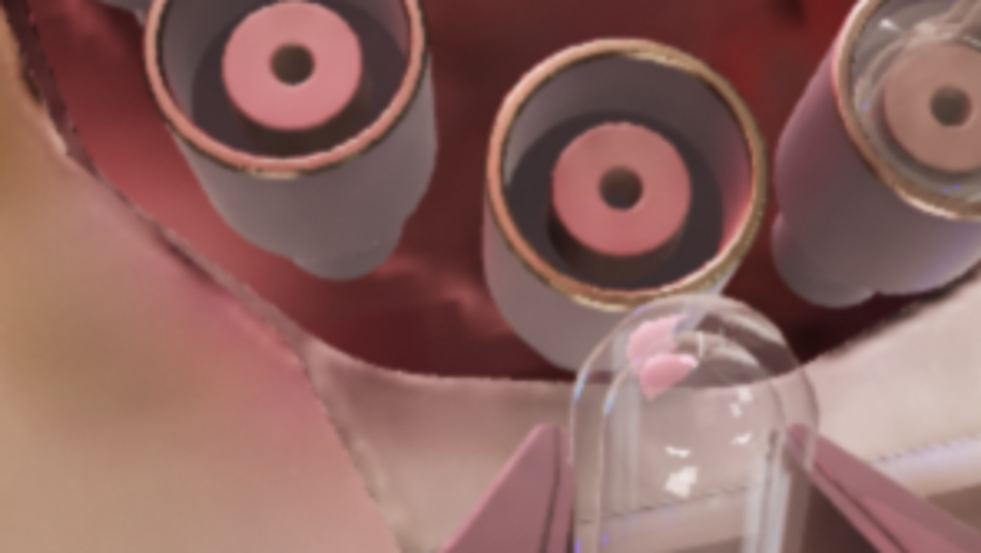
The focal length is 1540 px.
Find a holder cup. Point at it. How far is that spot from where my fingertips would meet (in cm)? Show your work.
Where the fingertips would meet: pixel (657, 466), depth ≈ 12.1 cm
Holder cup: pixel (293, 107), depth ≈ 21.8 cm
Ahead = object depth − fingertip depth = 21.8 − 12.1 = 9.7 cm
Right of the fingertips ≈ -4.5 cm
Down from the fingertips ≈ -3.5 cm
Total distance = √(ahead² + right² + down²) = √(9.7² + (-4.5)² + (-3.5)²) = 11.3 cm
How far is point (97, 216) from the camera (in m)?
0.258
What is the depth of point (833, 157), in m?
0.221
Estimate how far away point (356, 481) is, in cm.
25.2
